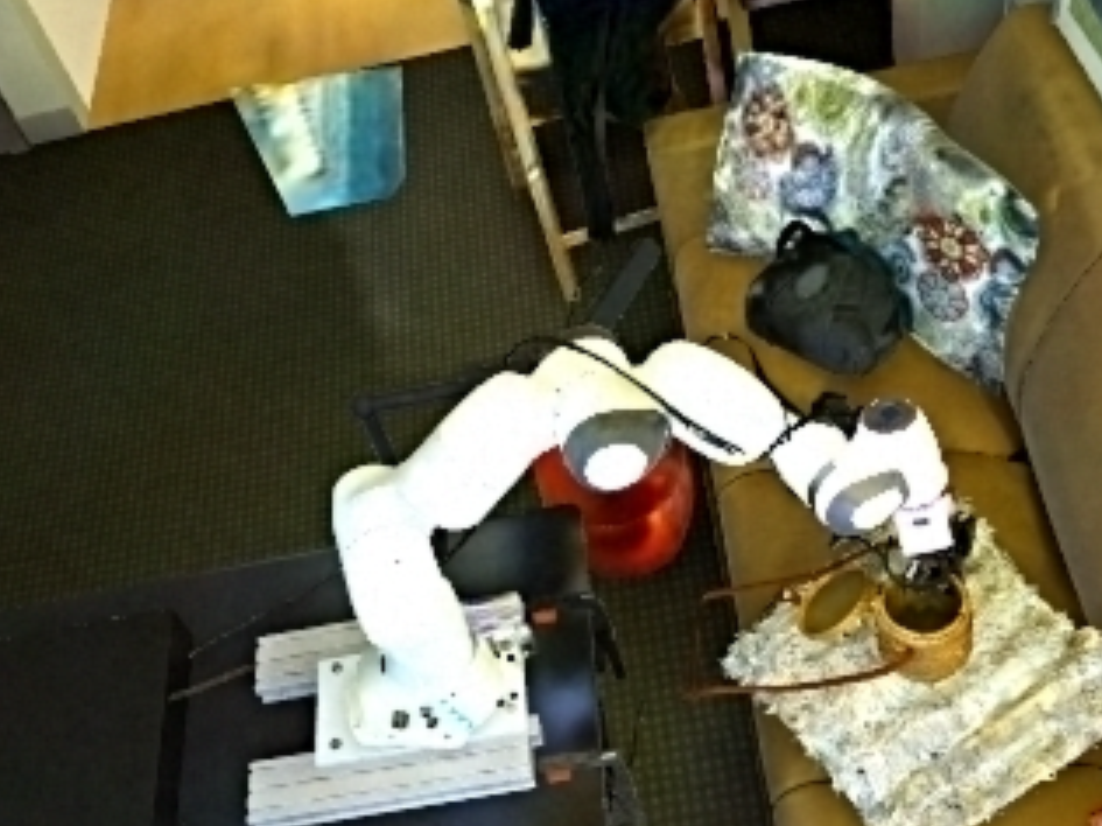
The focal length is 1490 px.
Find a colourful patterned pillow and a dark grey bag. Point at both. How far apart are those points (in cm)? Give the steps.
Colourful patterned pillow: pixel (963, 292), depth ≈ 252.7 cm
Dark grey bag: pixel (813, 295), depth ≈ 259.3 cm
Offset in the image plane ≈ 24.3 cm
Depth offset = 259.3 − 252.7 = 6.6 cm
Total distance = √(offset in the image plane² + depth offset²) = √(24.3² + 6.6²) = 25.2 cm
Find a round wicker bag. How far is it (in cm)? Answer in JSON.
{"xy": [841, 596], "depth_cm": 214.5}
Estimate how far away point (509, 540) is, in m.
2.27
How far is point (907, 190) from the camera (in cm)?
247.3
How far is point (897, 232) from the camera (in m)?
2.53
